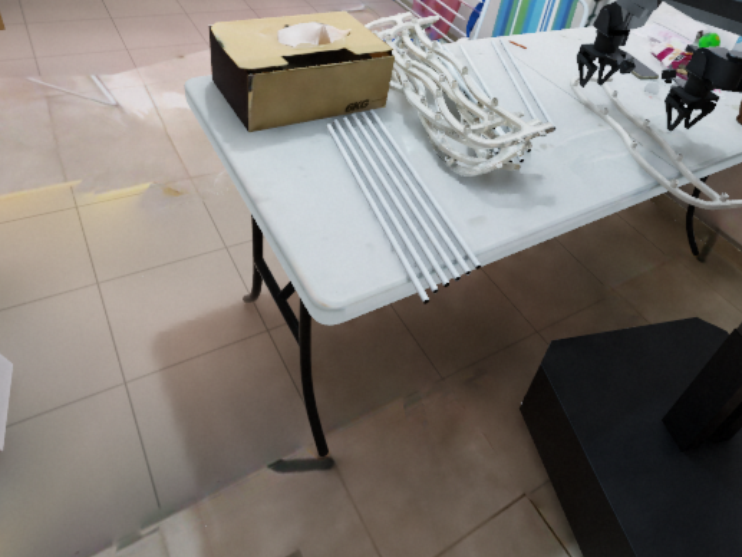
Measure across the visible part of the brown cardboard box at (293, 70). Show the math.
True size ≈ 39.5 cm
Endpoints: (212, 78), (394, 62)
Size in pixels = √((394 - 212)² + (78 - 62)²) = 183 px
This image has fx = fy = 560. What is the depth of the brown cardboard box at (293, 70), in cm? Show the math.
Distance from the camera = focal length × true size / size in pixels = 560 × 39.5 / 183 = 120.9 cm
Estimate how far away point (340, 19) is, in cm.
128.2
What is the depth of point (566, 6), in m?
2.281
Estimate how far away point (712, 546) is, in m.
1.125
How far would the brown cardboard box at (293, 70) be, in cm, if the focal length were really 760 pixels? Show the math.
Distance from the camera = focal length × true size / size in pixels = 760 × 39.5 / 183 = 164.0 cm
